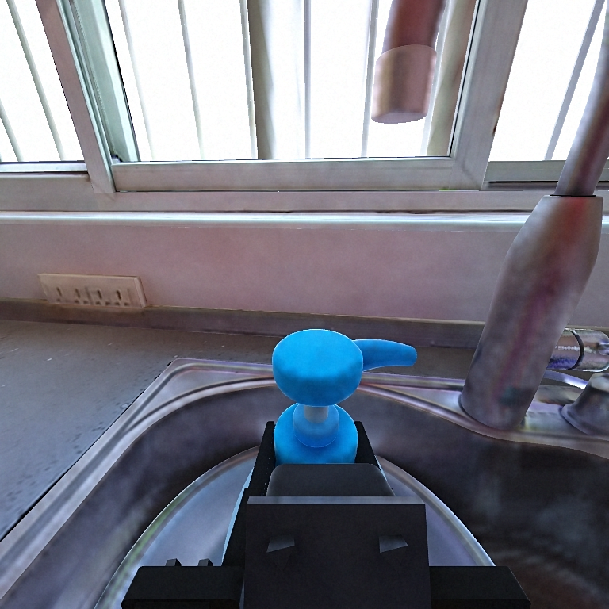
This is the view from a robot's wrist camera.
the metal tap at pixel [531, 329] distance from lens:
220mm
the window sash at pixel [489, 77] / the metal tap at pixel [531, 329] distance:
381mm
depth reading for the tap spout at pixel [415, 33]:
103mm
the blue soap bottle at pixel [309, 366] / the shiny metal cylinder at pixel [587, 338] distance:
295mm
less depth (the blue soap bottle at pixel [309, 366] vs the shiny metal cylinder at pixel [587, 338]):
the blue soap bottle
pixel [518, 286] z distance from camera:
218mm
